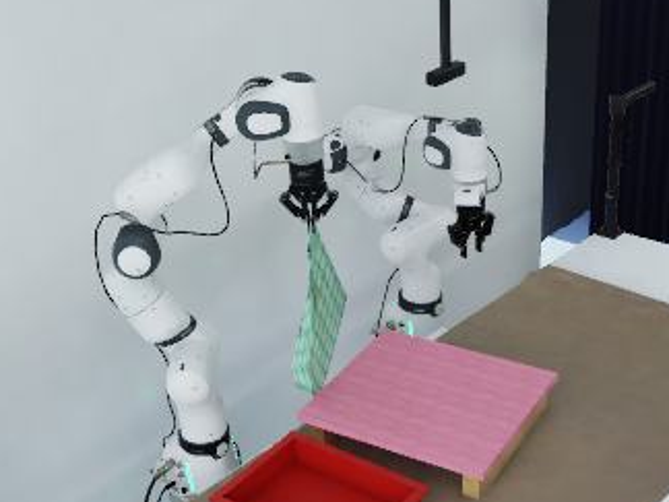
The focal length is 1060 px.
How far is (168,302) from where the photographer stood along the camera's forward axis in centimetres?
237.1

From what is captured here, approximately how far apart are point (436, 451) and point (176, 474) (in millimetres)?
680

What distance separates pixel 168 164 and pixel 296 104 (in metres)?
0.30

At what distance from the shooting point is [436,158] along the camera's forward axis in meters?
2.69

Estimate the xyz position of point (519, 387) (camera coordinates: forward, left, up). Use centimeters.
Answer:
(254.0, -44.2, -32.6)

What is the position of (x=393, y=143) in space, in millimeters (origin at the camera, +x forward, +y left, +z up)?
(2870, -159, 290)

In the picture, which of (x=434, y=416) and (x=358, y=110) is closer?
(x=434, y=416)

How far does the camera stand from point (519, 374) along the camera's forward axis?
258.6cm

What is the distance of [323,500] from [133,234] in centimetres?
72.4

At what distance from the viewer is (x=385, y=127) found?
9.346 feet

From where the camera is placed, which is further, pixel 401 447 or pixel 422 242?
pixel 422 242

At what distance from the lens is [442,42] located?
2.11 meters

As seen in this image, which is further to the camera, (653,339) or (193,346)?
(653,339)

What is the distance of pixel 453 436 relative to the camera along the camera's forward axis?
7.823ft

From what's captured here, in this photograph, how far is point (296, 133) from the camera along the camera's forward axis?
7.188 ft

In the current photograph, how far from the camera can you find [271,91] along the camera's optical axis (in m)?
2.16

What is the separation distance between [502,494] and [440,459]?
6.47 inches
